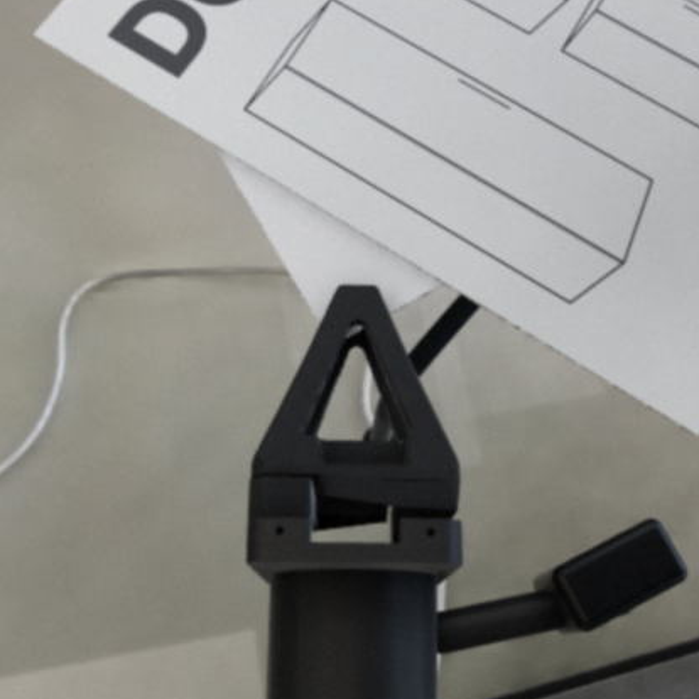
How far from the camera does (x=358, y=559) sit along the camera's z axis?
0.301m

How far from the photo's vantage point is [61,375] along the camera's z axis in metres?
1.108

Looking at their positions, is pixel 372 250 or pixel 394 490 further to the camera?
pixel 372 250

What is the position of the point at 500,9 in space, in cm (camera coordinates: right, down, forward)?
(6.1, -13.8, 41.1)

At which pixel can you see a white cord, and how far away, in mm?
(73, 299), 1132 mm

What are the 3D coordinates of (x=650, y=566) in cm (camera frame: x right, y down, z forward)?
(9.8, 7.1, 33.0)

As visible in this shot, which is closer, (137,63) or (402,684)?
(402,684)

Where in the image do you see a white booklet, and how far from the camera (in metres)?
[321,264], 0.382 metres

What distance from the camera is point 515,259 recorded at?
0.380 meters

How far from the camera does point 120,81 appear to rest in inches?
15.82

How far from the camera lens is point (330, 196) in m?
0.387

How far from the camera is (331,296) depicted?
378mm

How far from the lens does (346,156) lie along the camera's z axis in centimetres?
39.2

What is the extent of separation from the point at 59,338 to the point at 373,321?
826 mm

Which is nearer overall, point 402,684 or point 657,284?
point 402,684

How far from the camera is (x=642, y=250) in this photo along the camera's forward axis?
380mm

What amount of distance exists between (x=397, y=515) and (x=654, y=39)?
218mm

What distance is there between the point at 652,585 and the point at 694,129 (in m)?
0.179

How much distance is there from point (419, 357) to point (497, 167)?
0.513 meters
